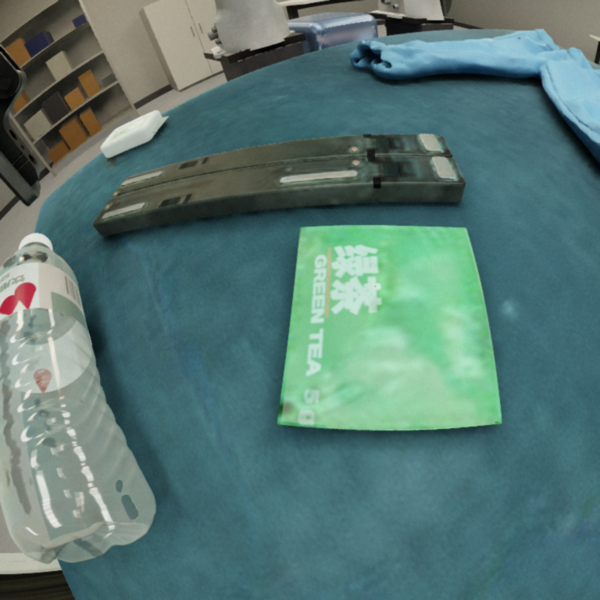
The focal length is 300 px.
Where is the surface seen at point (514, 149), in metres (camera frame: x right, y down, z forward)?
(0.170, -0.120, 0.176)

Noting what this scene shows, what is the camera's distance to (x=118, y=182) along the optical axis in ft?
0.832

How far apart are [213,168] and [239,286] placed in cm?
9.6

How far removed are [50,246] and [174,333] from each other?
0.143 meters

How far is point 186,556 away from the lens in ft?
0.288

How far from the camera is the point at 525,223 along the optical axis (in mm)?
140

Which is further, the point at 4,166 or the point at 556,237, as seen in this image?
the point at 556,237

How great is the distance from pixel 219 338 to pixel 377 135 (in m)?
0.161

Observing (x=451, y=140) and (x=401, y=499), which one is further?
(x=451, y=140)

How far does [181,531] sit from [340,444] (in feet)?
0.259

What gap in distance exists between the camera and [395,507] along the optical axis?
0.291 feet

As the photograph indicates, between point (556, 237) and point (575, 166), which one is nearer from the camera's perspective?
point (556, 237)

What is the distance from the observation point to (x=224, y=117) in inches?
10.86

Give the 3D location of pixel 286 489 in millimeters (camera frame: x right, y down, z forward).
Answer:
(-5, 73, 100)

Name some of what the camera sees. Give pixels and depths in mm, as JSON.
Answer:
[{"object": "long dark slab", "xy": [233, 174], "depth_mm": 180}, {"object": "small tissue pack", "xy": [113, 143], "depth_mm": 282}, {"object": "green flat packet", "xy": [401, 365], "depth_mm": 107}, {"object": "light blue sweatpants", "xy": [517, 51], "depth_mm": 288}]

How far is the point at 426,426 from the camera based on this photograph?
0.318 ft

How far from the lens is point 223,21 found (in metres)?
0.389

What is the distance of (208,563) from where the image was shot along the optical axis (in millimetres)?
86
